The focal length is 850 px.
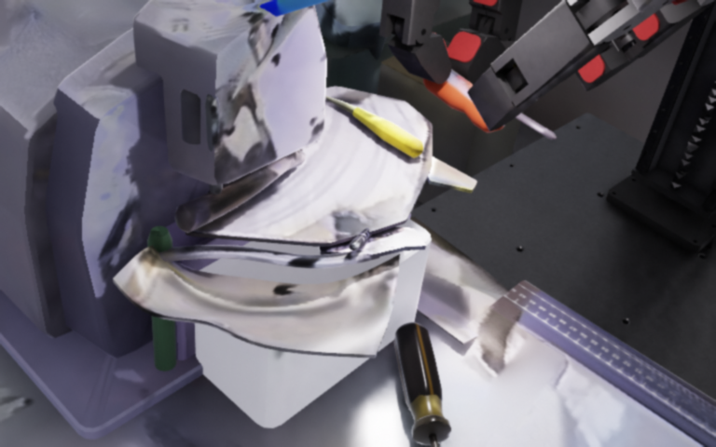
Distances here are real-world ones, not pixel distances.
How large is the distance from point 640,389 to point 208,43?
1.365ft

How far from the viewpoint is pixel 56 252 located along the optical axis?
565 millimetres

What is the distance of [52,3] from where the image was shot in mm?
572

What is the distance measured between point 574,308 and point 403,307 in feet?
2.01

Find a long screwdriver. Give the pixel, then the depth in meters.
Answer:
(419,364), 0.610 meters

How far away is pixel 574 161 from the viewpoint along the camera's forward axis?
1.47 meters

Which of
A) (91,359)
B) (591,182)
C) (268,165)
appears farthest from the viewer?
(591,182)

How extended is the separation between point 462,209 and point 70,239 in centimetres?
87.6

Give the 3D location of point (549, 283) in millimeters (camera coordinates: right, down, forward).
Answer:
(276, 86, 1226)

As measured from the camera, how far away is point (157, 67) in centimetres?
49.6

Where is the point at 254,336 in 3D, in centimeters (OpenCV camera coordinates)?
(-6.0, 6.6, 49.4)

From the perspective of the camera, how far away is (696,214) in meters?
1.36

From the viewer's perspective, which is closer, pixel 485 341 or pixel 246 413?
pixel 246 413

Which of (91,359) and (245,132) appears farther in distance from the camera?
(91,359)

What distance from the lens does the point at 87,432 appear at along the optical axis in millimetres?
562

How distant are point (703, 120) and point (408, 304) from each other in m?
0.80

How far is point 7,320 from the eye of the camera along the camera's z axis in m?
0.62

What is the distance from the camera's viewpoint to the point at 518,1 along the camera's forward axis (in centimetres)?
84.6
